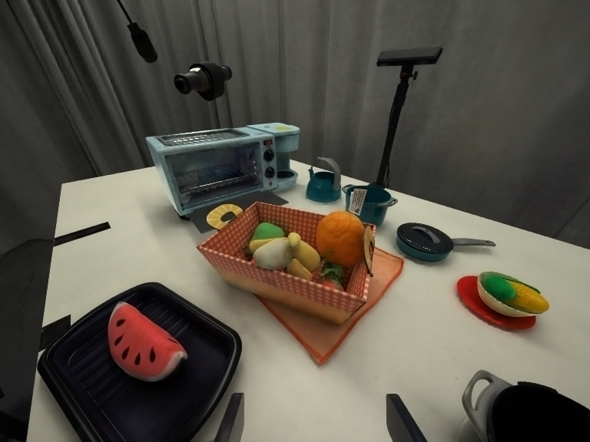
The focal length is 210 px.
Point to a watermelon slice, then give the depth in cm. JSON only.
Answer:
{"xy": [130, 328], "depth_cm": 26.6}

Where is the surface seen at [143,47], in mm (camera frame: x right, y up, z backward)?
(-57, 66, -78)

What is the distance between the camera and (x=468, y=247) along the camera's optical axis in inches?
19.08

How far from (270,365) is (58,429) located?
235 mm

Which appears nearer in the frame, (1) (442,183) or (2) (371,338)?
(2) (371,338)

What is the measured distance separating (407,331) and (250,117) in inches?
69.43

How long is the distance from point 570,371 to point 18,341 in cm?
203.8

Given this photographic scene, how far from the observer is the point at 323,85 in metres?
1.10

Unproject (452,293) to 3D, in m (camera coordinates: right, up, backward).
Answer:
(0.285, -0.131, -0.375)

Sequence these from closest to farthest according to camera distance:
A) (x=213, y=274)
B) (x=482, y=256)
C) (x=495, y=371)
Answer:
(x=495, y=371) < (x=213, y=274) < (x=482, y=256)

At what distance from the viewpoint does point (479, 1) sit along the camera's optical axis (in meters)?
0.52

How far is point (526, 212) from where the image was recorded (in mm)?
606

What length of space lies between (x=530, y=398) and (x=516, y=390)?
2.3 cm

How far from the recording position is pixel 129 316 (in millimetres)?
276

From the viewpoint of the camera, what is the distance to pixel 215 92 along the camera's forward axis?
150 mm

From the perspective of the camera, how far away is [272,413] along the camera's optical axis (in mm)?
237

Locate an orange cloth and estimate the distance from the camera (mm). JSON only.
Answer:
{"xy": [305, 331], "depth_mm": 316}

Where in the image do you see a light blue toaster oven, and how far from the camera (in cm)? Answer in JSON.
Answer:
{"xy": [238, 180], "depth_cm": 69.2}

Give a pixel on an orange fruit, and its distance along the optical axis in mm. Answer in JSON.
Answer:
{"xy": [334, 242], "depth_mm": 338}

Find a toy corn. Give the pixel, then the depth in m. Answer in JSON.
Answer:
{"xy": [515, 297], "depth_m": 0.306}

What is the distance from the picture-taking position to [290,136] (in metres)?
0.68

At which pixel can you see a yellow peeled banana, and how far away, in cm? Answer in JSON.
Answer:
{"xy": [285, 252], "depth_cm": 29.3}

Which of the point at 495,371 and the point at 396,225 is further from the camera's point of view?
the point at 396,225
